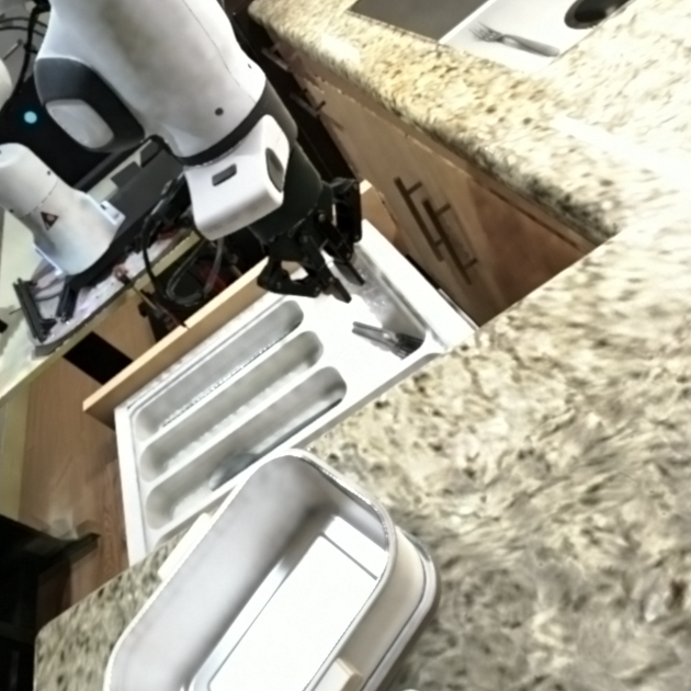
Input: What distance separates the wooden drawer seen at (172, 347) from the camera?
Output: Around 68.4 centimeters.
Input: how far away is the point at (637, 275) from the camera in this shot
Output: Its depth is about 39.0 centimeters.
Input: Compute the depth of the point at (94, 308) in camera coordinates.
Output: Roughly 99.4 centimeters.
